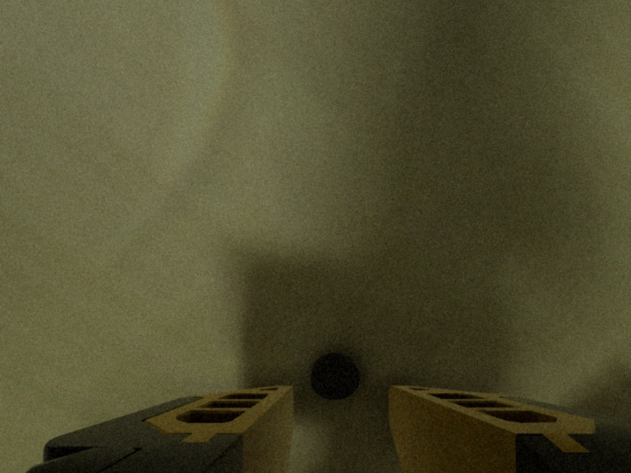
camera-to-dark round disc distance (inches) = 4
